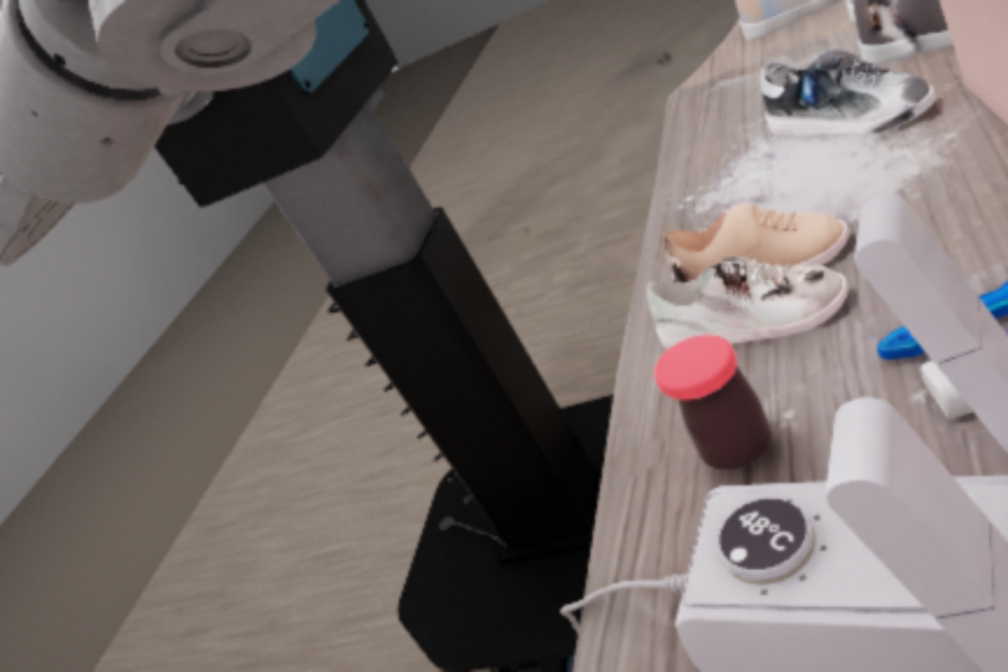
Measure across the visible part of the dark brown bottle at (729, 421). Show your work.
Actual size ≈ 5.3 cm
Opposite edges: (692, 440), (762, 405)
Apparent size = √((762 - 692)² + (440 - 405)²) = 78 px
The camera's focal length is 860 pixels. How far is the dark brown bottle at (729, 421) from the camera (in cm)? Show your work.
Depth = focal length × actual size / apparent size = 860 × 5.3 / 78 = 58.4 cm
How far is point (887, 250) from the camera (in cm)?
35.9
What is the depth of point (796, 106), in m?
0.916
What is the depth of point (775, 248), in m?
0.727
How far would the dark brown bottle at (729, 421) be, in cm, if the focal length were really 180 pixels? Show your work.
Depth = focal length × actual size / apparent size = 180 × 5.3 / 78 = 12.2 cm
